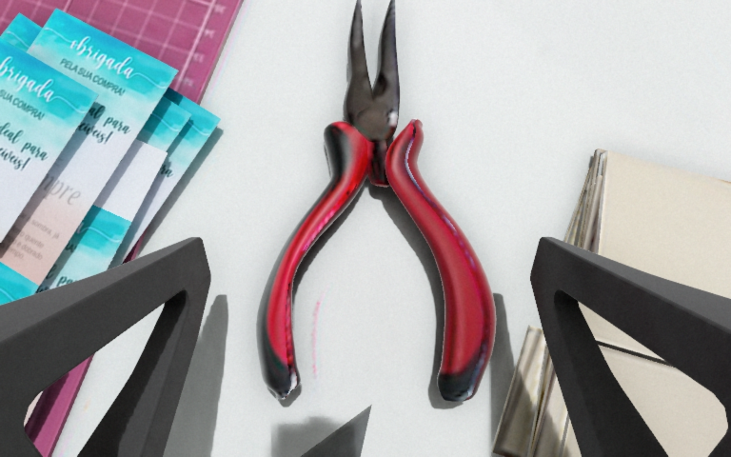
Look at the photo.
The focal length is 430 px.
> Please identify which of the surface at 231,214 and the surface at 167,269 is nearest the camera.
surface at 167,269
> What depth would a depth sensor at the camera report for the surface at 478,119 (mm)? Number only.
153
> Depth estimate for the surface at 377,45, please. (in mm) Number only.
157
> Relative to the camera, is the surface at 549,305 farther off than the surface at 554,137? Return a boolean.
false
